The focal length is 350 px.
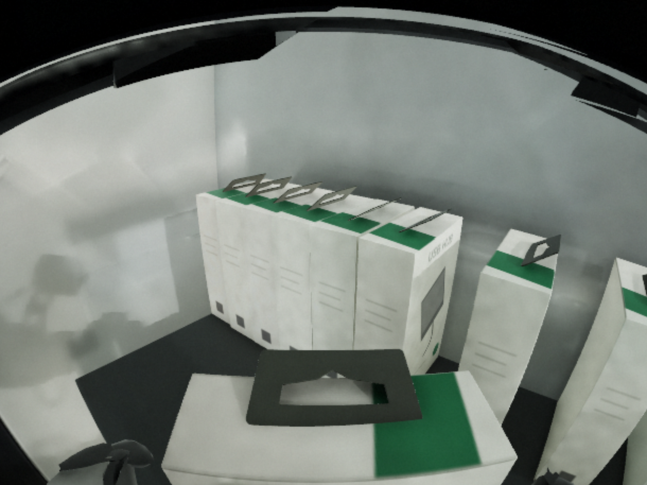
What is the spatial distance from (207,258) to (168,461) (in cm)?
33.4

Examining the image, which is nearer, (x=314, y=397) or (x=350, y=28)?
(x=350, y=28)

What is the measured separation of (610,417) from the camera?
0.469 feet

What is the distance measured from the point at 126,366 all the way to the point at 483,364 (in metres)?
0.35

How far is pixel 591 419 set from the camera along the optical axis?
15.3cm

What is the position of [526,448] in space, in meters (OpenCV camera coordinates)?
(0.172, 0.171, 0.221)

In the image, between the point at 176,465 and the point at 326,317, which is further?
the point at 326,317

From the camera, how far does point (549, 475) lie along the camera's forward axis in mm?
77

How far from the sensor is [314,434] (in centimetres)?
8.9

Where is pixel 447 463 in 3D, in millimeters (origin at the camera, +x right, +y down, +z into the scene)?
(33, 59, 76)

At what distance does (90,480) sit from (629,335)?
232 millimetres

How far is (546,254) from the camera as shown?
0.605 ft

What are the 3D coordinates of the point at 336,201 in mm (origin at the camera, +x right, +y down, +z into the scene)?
(13, -39, 329)

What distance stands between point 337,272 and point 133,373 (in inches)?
9.74

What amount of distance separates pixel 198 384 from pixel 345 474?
0.06 meters

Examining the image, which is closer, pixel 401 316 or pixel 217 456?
pixel 217 456

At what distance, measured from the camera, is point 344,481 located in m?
0.07

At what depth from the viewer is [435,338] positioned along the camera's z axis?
313mm

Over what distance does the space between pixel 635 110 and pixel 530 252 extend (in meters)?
0.23

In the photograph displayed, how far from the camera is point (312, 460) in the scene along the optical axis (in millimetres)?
80

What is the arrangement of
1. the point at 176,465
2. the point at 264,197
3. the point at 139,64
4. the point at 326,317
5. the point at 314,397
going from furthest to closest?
the point at 264,197 → the point at 326,317 → the point at 314,397 → the point at 176,465 → the point at 139,64

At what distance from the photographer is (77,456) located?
5.9cm

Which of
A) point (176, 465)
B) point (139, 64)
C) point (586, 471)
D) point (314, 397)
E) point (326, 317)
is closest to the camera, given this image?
point (139, 64)
